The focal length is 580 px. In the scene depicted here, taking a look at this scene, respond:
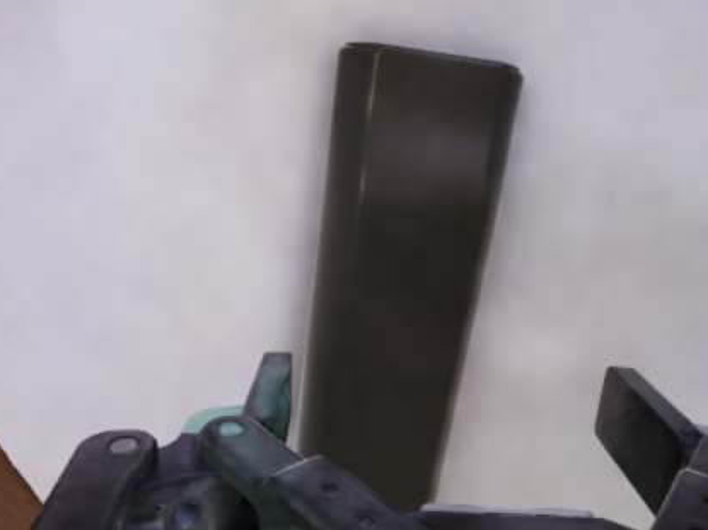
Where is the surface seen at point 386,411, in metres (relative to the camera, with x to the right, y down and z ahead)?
(0.010, 0.047, 0.183)

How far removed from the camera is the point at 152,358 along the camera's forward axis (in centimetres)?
20.3

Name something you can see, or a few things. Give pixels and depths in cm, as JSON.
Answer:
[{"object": "dark elongated block", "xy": [388, 311], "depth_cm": 17.4}]

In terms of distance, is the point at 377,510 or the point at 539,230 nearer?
the point at 377,510

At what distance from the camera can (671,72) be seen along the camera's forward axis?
0.18 m

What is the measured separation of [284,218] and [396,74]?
58mm

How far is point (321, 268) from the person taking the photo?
0.18m

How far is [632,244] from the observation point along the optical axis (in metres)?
0.20

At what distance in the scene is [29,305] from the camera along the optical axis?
0.20 metres

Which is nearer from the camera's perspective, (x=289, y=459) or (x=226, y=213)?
(x=289, y=459)

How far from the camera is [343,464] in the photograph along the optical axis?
0.19 m

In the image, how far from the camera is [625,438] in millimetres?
141

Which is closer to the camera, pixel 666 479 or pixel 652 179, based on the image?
pixel 666 479

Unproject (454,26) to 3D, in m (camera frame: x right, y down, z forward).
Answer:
(0.030, -0.070, 0.175)

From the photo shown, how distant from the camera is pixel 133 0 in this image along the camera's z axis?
171 millimetres

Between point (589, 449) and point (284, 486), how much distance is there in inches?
6.72

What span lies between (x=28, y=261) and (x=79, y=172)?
3.5 centimetres

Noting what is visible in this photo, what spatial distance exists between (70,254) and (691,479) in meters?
0.18
